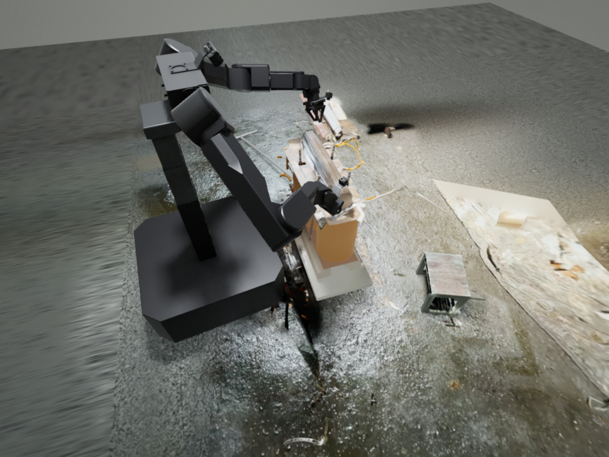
Distance of the stool at (444, 280) from the lens? Report lengths in m. Just the number.
1.49

From this vantage point, how far off is the spot at pixel (286, 190)? Report lengths in m. Just the number.
2.03

Tell me how far into the scene the spot at pixel (326, 162) sits, measured from the camera. Report lengths in m. Just the number.
1.41

the depth at the spot at pixel (188, 333)? Report lengths in m. Just the number.
1.42

If you stretched a string from the stool at (444, 280) straight to the spot at pixel (155, 269), how long would it be? Report lengths in m. Just the number.
1.31

Straight-line distance, the spot at pixel (286, 190) to the spot at pixel (225, 315)? Report lengths in m. Just the number.
0.90

